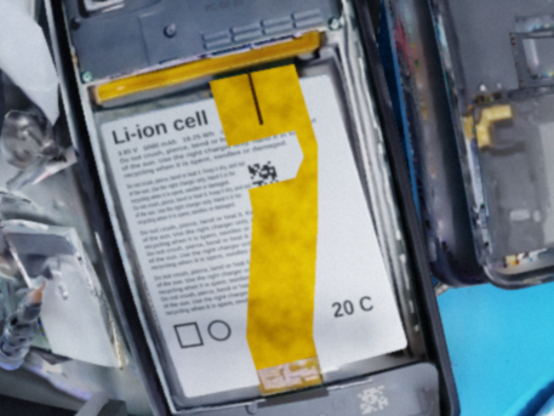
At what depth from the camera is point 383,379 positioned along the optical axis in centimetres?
16.8

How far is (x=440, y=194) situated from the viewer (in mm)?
160

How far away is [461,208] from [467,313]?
0.142 feet

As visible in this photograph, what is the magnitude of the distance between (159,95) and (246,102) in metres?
0.023

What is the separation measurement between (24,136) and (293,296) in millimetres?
89

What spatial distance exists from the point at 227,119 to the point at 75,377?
0.370ft

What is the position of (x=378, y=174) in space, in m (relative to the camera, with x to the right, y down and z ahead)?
(0.025, -0.008, 0.158)

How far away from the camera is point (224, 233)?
0.537 feet

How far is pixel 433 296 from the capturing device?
6.48 inches

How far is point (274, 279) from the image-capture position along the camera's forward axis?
0.541ft

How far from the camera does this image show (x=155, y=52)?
0.510ft

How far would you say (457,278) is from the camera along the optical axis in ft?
0.544

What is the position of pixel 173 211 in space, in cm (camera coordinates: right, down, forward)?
(-2.7, 0.1, 16.4)

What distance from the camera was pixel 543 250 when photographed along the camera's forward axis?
0.159 m

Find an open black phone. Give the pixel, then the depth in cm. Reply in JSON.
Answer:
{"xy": [283, 85], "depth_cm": 15.5}
